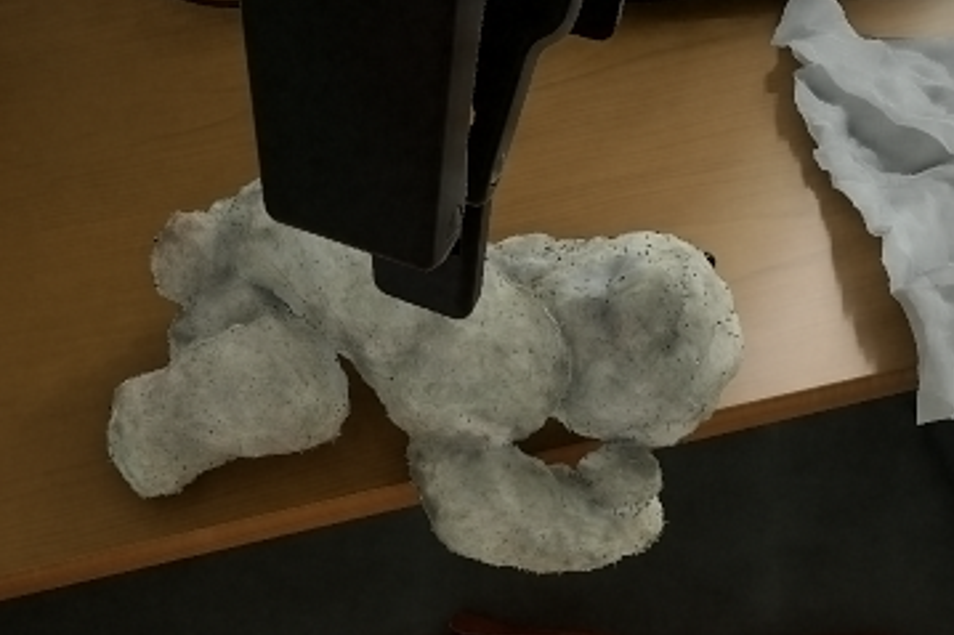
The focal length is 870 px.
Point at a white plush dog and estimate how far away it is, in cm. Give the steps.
Pixel: (256, 290)
Endpoints: (173, 320), (698, 423)
Apparent span = √((698 - 173)² + (423 - 320)²) = 535 px
Actual span ≈ 15.9 cm
Distance from the camera = focal length × actual span / apparent span = 870 × 15.9 / 535 = 25.9 cm
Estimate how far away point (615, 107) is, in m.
0.370
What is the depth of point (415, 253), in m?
0.120
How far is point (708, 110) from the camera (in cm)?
36.8
